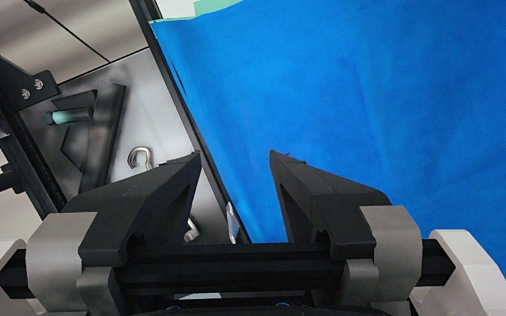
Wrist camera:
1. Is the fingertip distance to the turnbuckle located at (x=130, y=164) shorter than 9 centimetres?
no
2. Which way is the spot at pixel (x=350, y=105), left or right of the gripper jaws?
Right.
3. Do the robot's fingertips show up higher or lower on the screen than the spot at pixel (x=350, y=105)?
The robot's fingertips are lower in the picture.
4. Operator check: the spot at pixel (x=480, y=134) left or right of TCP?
Right.
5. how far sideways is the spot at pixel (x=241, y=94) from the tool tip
About 0.4 centimetres to the right, I think.
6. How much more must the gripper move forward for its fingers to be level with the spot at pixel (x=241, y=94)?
Approximately 13.4 centimetres.
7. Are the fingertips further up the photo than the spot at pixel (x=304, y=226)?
Yes.
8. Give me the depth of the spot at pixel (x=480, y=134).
The depth is 29.0 centimetres.
